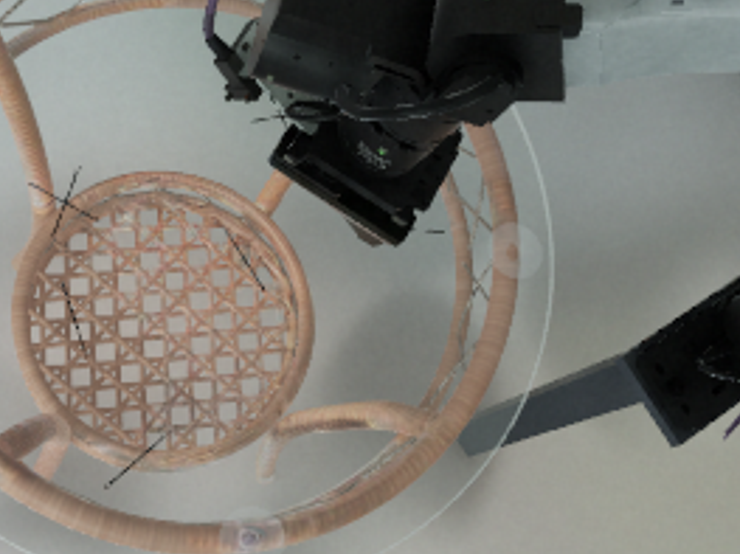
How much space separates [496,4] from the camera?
1.582ft

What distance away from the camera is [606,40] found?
47.7cm

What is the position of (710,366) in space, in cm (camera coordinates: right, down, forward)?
(25.0, 6.8, 79.5)

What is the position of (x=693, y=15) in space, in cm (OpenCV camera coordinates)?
(13.7, -11.1, 46.5)

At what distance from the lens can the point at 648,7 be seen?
0.468 meters

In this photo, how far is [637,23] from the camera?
47.0cm

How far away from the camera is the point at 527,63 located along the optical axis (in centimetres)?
49.4

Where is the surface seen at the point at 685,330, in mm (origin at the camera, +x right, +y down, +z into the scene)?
(242, 42, 833)

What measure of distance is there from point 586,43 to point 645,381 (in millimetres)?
403

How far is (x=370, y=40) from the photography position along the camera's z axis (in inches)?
20.57

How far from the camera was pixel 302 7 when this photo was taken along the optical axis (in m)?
0.515

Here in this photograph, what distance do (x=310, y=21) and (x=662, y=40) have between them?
0.163 metres

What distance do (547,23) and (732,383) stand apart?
0.457 metres

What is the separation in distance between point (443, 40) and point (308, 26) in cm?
7.3

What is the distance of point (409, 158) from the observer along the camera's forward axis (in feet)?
2.027

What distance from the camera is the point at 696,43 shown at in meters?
0.479

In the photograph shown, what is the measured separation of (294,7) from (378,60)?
0.049 m
